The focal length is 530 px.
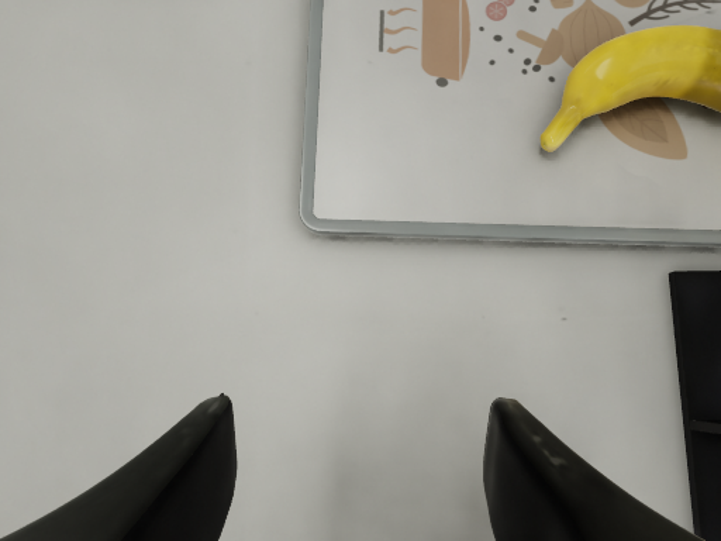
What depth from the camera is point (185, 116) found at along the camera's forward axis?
30.6 centimetres

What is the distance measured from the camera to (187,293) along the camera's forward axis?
0.290 meters

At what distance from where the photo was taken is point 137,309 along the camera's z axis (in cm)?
28.9

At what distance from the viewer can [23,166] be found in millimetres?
302

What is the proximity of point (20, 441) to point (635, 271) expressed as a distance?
1.112 feet

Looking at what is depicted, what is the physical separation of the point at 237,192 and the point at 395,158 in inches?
3.54

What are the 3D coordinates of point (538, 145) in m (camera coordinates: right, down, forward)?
(0.097, -0.068, 0.291)

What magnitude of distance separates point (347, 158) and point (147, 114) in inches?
4.71

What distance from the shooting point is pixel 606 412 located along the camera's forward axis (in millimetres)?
279

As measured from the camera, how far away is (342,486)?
273 mm

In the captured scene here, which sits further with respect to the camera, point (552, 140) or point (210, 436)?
point (552, 140)

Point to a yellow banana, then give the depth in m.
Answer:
(631, 76), 0.265 m

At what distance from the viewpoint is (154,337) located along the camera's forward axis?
0.286 metres

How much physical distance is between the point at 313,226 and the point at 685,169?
20.3cm

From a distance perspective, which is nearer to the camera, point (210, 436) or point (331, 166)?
point (210, 436)

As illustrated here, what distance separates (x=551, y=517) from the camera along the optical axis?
0.261 ft

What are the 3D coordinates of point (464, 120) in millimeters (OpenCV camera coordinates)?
(57, -83, 294)
